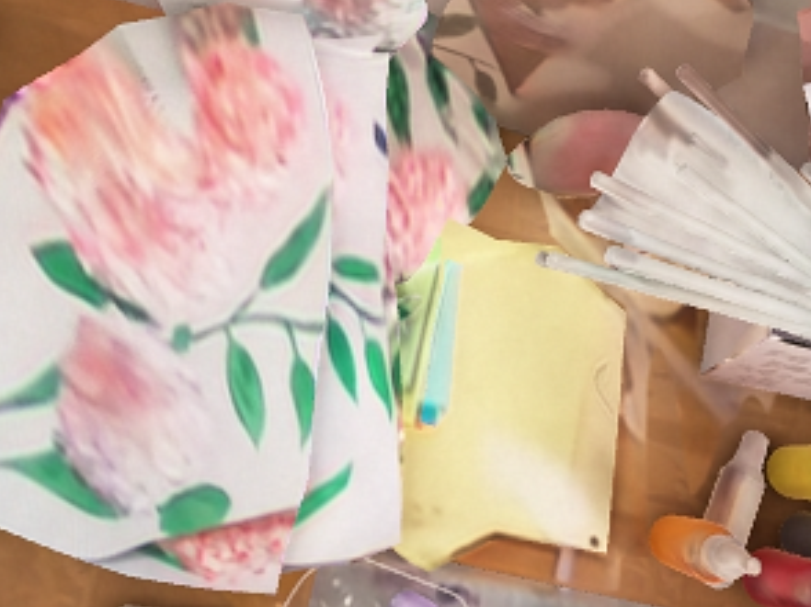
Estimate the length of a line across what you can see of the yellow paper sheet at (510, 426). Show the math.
Physical span ≈ 18.4 cm
Opposite edges: (500, 540), (528, 243)
Apparent span = √((528 - 500)² + (540 - 243)²) = 298 px
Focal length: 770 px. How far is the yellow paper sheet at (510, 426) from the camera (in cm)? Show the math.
Depth = focal length × physical span / apparent span = 770 × 18.4 / 298 = 47.5 cm
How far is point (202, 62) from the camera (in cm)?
43.2
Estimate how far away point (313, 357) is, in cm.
42.2
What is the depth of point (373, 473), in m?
0.44
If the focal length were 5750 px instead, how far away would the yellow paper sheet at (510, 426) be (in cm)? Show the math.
Depth = focal length × physical span / apparent span = 5750 × 18.4 / 298 = 355.0 cm
